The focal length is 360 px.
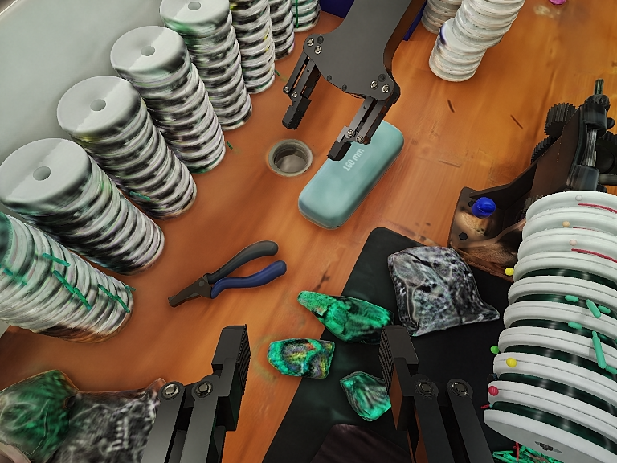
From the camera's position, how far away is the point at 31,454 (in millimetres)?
293

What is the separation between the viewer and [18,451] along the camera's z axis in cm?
29.0

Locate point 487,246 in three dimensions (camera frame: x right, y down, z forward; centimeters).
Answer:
(18.6, 1.5, 37.6)

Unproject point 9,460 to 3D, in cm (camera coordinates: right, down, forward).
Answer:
(-25.4, 19.5, 30.7)

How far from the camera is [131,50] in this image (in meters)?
0.331

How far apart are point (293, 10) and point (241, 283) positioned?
1.338ft

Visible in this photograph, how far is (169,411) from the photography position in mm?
103

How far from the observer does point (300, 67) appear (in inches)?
12.36

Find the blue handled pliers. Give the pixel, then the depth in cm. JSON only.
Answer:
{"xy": [279, 265], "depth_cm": 38.7}

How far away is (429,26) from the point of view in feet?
1.829

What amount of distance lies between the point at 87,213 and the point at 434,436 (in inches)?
11.69

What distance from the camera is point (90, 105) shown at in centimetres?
30.6

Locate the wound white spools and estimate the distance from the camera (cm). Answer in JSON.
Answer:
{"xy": [70, 313], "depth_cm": 30.1}

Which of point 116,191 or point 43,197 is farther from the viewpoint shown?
point 116,191

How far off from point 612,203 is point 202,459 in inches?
10.31

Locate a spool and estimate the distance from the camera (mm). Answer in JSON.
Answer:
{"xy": [568, 329], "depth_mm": 197}

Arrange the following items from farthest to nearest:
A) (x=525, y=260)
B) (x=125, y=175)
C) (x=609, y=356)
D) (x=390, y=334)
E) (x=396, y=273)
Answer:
(x=396, y=273)
(x=125, y=175)
(x=525, y=260)
(x=609, y=356)
(x=390, y=334)

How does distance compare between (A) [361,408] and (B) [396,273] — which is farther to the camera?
(B) [396,273]

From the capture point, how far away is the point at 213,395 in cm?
10.8

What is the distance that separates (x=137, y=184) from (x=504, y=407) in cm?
35.0
